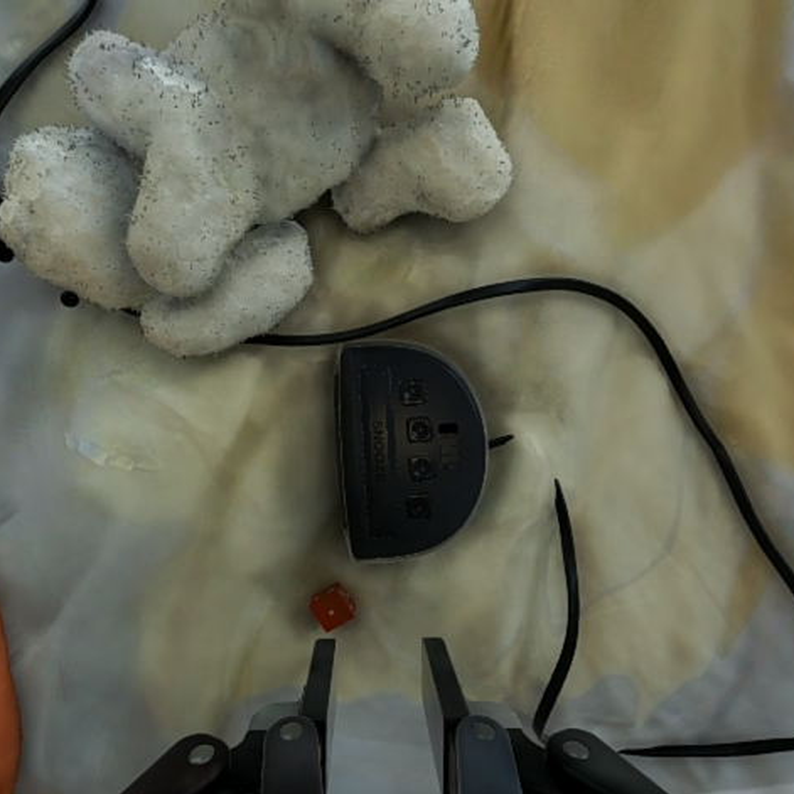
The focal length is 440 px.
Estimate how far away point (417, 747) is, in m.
0.23
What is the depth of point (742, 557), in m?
0.22
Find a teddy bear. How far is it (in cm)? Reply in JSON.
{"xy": [105, 231], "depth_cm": 15.6}
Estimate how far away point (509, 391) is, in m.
0.21
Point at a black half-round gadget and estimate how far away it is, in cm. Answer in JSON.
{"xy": [385, 491], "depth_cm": 18.0}
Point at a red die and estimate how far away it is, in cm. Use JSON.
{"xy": [331, 614], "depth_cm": 20.7}
